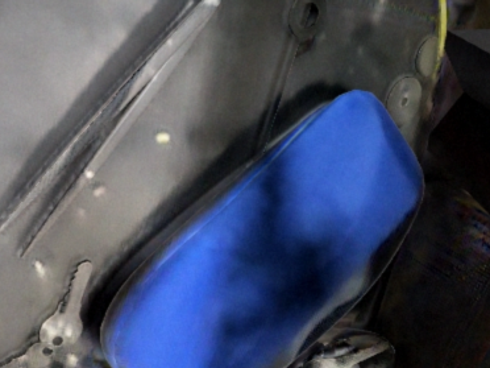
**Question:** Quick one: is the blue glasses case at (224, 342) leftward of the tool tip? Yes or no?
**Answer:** No

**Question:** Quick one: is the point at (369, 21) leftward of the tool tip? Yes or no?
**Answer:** No

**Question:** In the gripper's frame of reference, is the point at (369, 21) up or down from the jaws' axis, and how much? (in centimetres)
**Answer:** Down 2.4 cm

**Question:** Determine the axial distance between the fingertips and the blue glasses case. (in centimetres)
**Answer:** 11.3 cm

